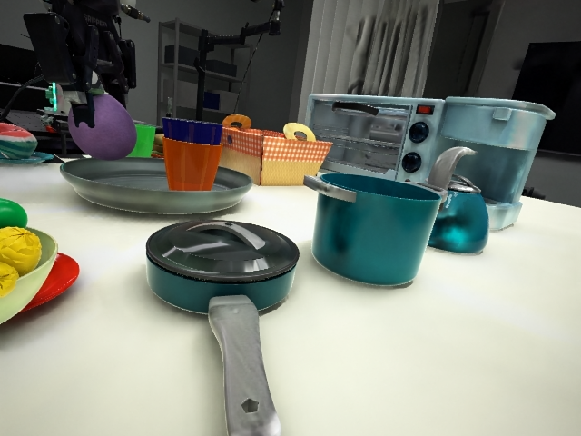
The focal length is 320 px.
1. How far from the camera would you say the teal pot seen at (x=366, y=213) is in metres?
0.263
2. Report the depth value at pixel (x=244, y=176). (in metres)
0.530
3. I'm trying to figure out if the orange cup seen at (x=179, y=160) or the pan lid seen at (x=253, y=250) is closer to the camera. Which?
pan lid
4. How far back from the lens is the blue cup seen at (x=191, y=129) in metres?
0.396
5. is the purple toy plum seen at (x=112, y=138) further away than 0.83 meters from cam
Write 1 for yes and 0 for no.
0
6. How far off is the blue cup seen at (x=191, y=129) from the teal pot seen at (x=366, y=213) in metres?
0.250
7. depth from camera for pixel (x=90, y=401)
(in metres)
0.140
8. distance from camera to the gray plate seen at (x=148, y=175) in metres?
0.553
